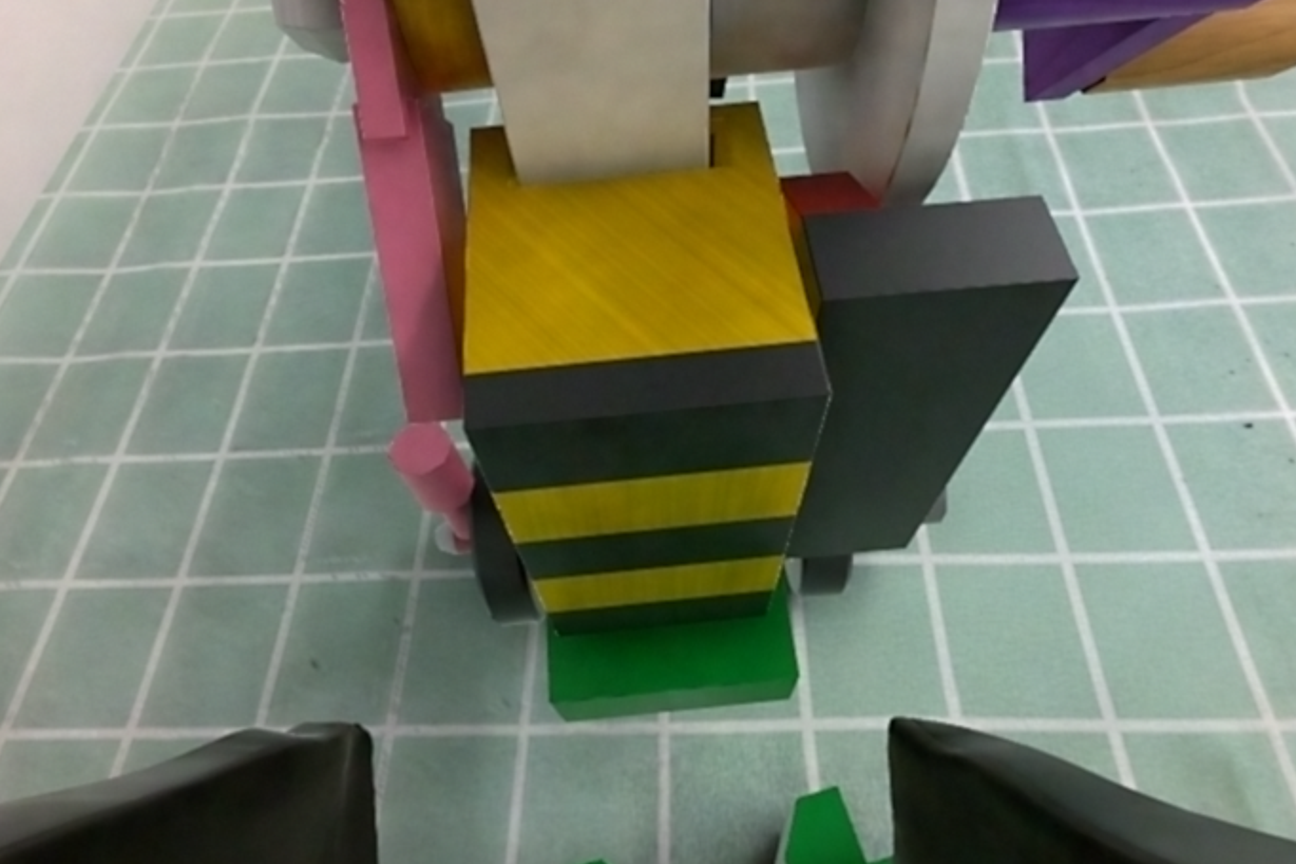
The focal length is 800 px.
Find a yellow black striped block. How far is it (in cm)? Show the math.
Pixel: (698, 327)
Edges: (463, 387), (820, 353)
Apparent size = √((820 - 463)² + (387 - 353)²) = 359 px
Real size ≈ 3.2 cm
Depth = focal length × real size / apparent size = 800 × 3.2 / 359 = 7.1 cm
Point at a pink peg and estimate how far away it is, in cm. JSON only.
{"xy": [419, 466], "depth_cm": 18.2}
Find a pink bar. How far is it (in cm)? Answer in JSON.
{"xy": [400, 192], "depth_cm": 8.4}
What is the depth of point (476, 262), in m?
0.078
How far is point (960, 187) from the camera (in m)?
0.314
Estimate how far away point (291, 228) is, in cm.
33.8
